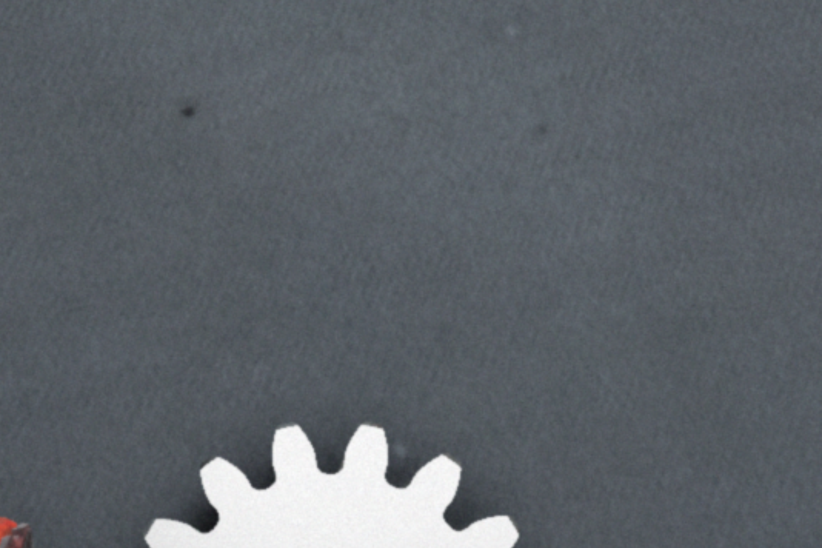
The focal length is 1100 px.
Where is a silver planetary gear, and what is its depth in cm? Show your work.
Location: (405, 544)
Opposite edges: (151, 547), (511, 547)
Span in the image = 511 − 151 = 360 px
Physical span ≈ 3.5 cm
Distance = focal length × physical span / span in the image = 1100 × 3.5 / 360 = 10.7 cm
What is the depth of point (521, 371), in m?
0.138
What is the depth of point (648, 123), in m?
0.146
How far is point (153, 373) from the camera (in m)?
0.138
